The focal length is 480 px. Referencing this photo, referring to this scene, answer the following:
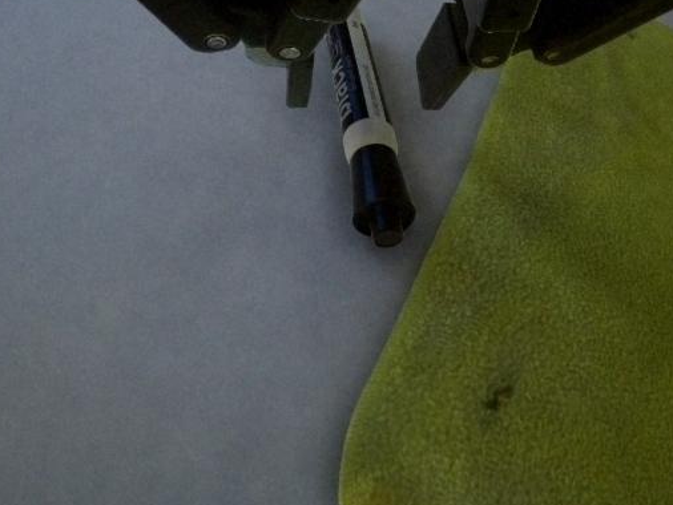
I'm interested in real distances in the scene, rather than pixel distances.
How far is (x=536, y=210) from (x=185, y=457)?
5.09 inches

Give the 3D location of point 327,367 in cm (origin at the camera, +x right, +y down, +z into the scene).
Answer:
(-0.2, 2.9, 11.9)

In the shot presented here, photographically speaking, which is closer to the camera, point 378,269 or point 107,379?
point 107,379

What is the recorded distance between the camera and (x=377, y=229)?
129mm

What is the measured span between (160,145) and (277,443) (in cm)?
10.6

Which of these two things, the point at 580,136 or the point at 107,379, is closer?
the point at 107,379

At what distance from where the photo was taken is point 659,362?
0.12 m

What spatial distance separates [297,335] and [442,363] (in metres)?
0.04

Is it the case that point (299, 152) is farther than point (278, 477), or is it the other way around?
point (299, 152)

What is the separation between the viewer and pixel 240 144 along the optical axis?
159mm

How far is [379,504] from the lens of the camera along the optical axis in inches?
3.82

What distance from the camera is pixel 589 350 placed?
12.5cm

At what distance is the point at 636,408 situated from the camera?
0.378 ft

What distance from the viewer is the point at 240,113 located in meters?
0.17

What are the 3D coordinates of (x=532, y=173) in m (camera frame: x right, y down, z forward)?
(0.071, -0.027, 0.162)

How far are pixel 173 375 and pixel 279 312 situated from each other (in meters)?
0.03

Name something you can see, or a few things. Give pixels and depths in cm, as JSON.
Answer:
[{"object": "dry erase marker", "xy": [345, 53], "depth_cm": 16.7}]

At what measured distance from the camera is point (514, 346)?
12.4cm
